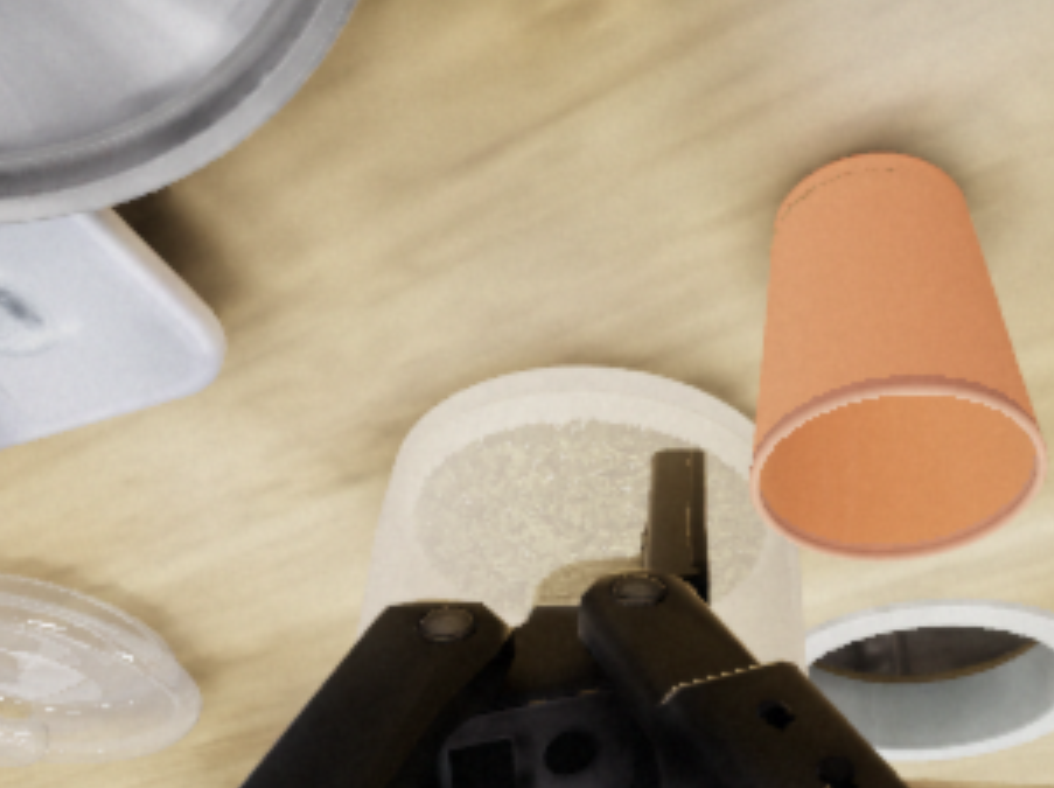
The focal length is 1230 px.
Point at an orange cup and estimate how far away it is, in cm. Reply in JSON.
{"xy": [856, 439], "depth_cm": 19.6}
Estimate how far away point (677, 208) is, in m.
0.20
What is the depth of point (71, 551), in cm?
28.5
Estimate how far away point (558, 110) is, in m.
0.18
